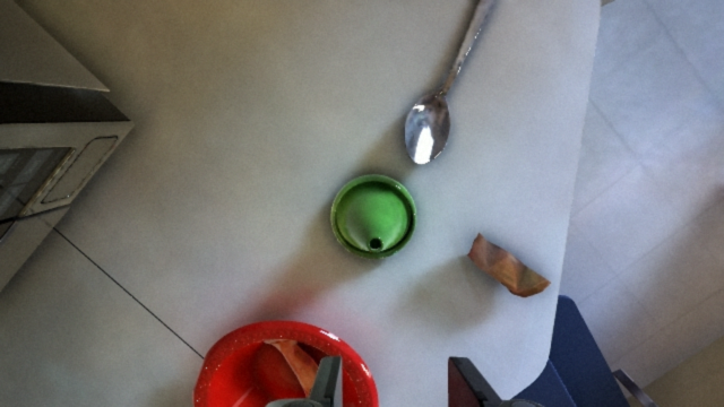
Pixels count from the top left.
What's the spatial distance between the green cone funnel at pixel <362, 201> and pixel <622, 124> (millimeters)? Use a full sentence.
The direct distance between the green cone funnel at pixel <362, 201> and pixel <622, 124> works out to 998 millimeters.
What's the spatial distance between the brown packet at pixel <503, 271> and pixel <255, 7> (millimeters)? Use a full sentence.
The direct distance between the brown packet at pixel <503, 271> and pixel <255, 7> works out to 279 millimeters.
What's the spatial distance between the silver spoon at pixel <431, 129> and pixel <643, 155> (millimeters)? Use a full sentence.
The direct distance between the silver spoon at pixel <431, 129> and pixel <643, 155> works out to 993 millimeters.
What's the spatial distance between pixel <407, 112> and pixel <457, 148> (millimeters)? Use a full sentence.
The direct distance between pixel <407, 112> and pixel <457, 148> works out to 49 millimeters.
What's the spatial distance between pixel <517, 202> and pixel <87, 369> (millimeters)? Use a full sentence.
The direct distance between pixel <517, 202> and pixel <87, 369> works out to 422 millimeters.
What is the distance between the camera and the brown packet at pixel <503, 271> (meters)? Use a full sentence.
The brown packet at pixel <503, 271> lies at roughly 0.299 meters from the camera.
